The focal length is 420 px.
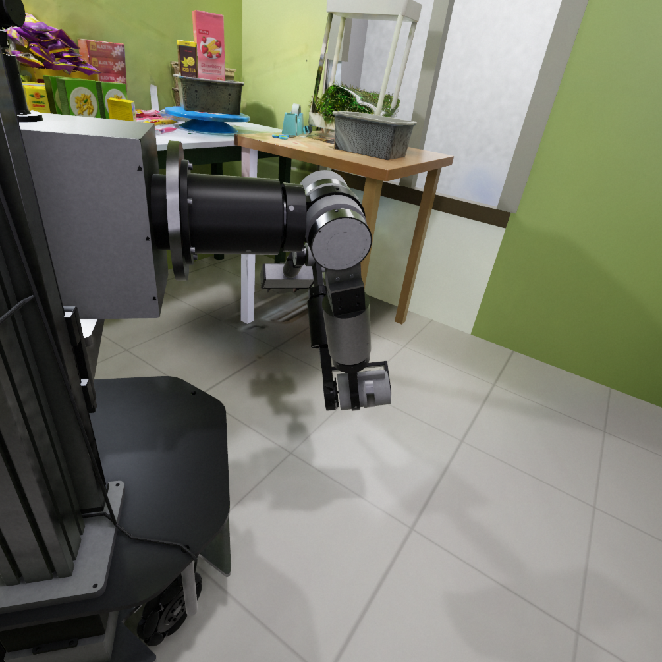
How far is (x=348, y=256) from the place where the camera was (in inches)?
26.63

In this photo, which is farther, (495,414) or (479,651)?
(495,414)

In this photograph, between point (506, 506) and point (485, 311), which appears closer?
point (506, 506)

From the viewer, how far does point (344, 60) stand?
1900mm

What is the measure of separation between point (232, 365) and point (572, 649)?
1.26m

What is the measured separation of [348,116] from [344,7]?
1.504ft

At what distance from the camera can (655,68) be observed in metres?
1.34

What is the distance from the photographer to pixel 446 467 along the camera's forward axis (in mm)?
1291

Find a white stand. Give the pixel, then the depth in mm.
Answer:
(362, 8), 1471 mm

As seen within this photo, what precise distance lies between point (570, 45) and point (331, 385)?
56.78 inches

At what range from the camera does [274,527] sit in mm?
1055

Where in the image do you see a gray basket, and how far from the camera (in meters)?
(386, 144), 1.365 meters

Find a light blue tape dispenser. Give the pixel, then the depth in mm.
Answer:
(292, 128), 1651 mm

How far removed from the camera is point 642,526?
1186 mm

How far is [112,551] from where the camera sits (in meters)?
0.65

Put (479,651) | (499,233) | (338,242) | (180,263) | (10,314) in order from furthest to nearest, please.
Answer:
(499,233) > (479,651) > (338,242) > (180,263) > (10,314)

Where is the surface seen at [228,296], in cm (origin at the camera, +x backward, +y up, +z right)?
(-208.3, 17.2, -50.3)

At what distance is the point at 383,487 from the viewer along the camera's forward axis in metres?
1.20

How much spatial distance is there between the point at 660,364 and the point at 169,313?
2016mm

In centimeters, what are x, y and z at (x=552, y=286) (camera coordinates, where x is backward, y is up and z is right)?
(-174.8, 18.2, 91.3)
